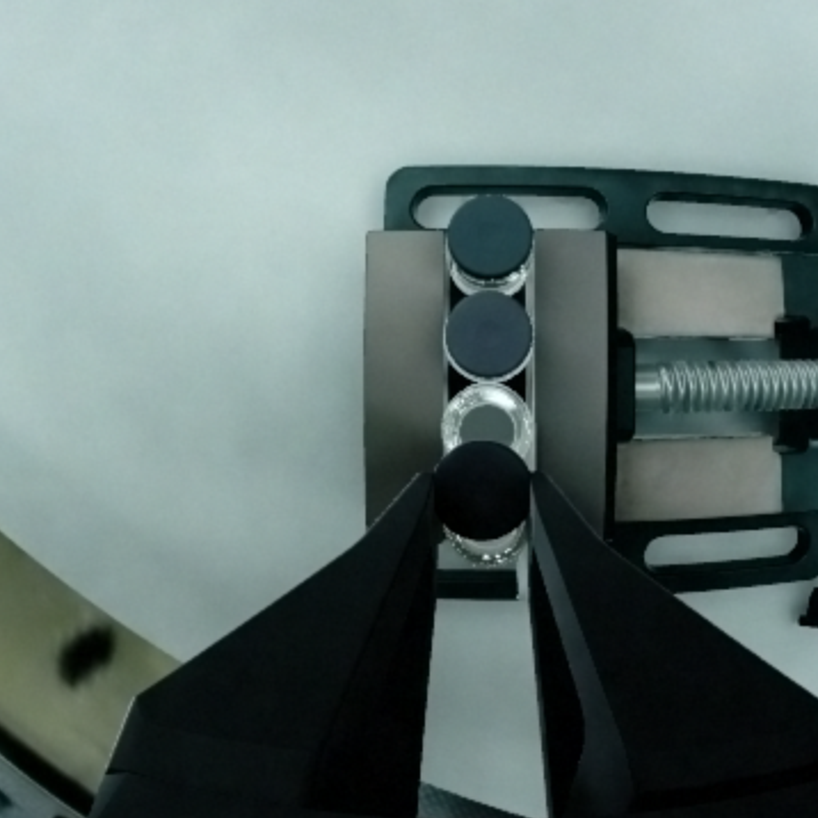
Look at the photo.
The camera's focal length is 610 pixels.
The black rubber stopper @ x=478, y=469 is approximately 17 millimeters in width.
The bench vise @ x=595, y=364 and the black rubber stopper @ x=478, y=469 differ in depth, and the closer of them is the black rubber stopper.
Taking depth into account, the bench vise @ x=595, y=364 and the black rubber stopper @ x=478, y=469 are 49 millimeters apart.
